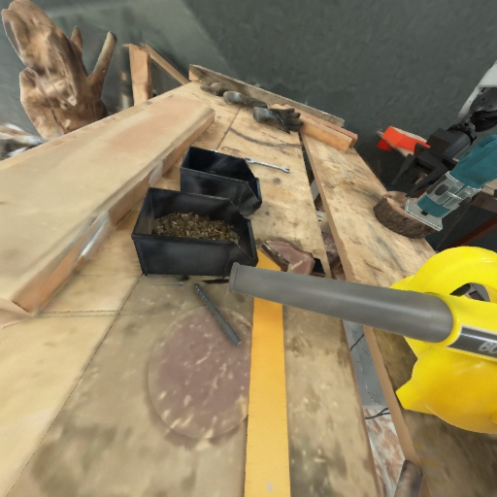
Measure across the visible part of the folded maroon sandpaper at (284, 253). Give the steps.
True size ≈ 8.2 cm
Edges: (268, 245), (312, 269)
Size in pixels = √((312 − 268)² + (269 − 245)²) = 50 px
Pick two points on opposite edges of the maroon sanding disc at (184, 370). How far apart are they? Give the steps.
True size ≈ 10.2 cm
Edges: (148, 369), (250, 374)
Size in pixels = √((250 − 148)² + (374 − 369)²) = 102 px
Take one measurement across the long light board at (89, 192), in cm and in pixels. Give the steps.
True size ≈ 15.2 cm
Edges: (44, 151), (122, 222)
Size in pixels = √((122 − 44)² + (222 − 151)²) = 105 px
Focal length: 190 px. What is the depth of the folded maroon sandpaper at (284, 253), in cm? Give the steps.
Depth = focal length × true size / size in pixels = 190 × 8.2 / 50 = 31.2 cm
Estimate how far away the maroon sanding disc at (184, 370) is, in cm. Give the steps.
Depth = focal length × true size / size in pixels = 190 × 10.2 / 102 = 19.0 cm
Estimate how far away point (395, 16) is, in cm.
109.2
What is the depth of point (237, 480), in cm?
15.4
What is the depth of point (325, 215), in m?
0.492
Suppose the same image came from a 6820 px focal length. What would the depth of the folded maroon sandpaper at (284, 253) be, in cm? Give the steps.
Depth = focal length × true size / size in pixels = 6820 × 8.2 / 50 = 1118.5 cm
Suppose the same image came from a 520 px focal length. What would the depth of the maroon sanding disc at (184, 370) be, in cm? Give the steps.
Depth = focal length × true size / size in pixels = 520 × 10.2 / 102 = 52.0 cm
